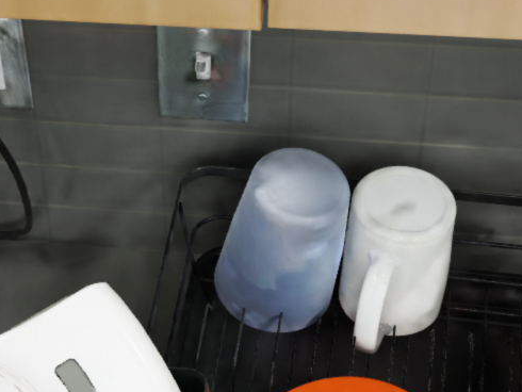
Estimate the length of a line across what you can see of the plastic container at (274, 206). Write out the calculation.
True span ~ 8.1 cm
Edge pixels: (230, 226), (341, 254)
Apparent span = sqrt((341 - 230)**2 + (254 - 226)**2) = 114 px
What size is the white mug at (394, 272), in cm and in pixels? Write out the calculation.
True span ~ 12.5 cm
Edge pixels: (386, 335), (408, 167)
Apparent span = sqrt((408 - 386)**2 + (335 - 167)**2) = 169 px
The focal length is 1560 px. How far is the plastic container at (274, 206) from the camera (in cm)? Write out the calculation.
Distance from the camera = focal length * true span / apparent span = 1560 * 8.1 / 114 = 110.8 cm
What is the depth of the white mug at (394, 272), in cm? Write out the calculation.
Distance from the camera = focal length * true span / apparent span = 1560 * 12.5 / 169 = 115.4 cm
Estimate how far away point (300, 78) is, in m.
1.114
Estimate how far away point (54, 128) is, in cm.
119.4
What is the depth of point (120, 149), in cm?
120.0
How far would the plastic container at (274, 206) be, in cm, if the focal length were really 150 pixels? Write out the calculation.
Distance from the camera = focal length * true span / apparent span = 150 * 8.1 / 114 = 10.7 cm
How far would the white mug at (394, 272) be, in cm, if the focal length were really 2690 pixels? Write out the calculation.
Distance from the camera = focal length * true span / apparent span = 2690 * 12.5 / 169 = 199.0 cm
